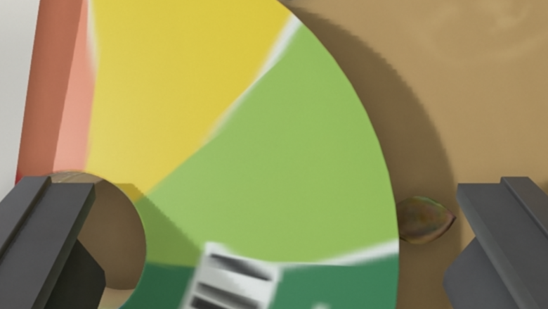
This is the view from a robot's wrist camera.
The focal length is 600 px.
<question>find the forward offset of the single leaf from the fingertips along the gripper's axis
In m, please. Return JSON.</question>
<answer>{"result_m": 0.03}</answer>
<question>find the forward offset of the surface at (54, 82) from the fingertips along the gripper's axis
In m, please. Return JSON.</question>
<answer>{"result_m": 0.01}</answer>
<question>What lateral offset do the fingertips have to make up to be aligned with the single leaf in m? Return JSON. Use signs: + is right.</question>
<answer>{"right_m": 0.03}</answer>
